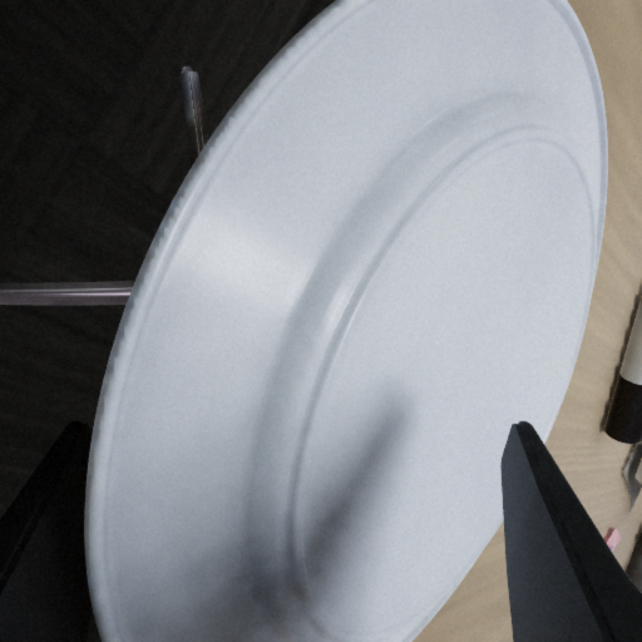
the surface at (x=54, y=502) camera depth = 3.3 inches.
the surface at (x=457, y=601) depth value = 8.5 inches.
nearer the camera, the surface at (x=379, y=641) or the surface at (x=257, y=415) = The surface at (x=257, y=415).
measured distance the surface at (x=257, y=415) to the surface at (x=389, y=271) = 1.3 inches.
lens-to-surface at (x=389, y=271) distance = 3.7 inches.
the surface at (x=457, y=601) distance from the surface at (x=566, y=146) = 6.8 inches.
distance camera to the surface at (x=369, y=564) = 4.8 inches.
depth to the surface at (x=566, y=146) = 5.0 inches.
